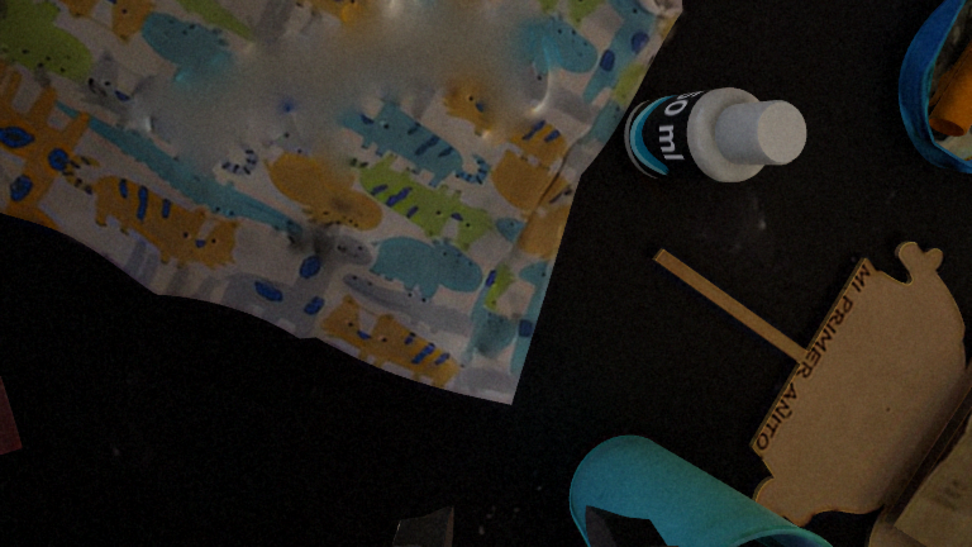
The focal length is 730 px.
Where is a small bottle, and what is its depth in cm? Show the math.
Location: (665, 142)
Edge pixels: (689, 93), (696, 180)
Size in pixels = sqrt((696 - 689)**2 + (180 - 93)**2) = 87 px
Actual size ~ 3.4 cm
Distance from the camera = focal length * actual size / size in pixels = 730 * 3.4 / 87 = 28.5 cm
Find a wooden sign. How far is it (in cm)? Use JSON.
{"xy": [873, 393], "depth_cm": 37.7}
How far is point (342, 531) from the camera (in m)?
0.310
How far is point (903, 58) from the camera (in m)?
0.358
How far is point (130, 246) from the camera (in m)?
0.270
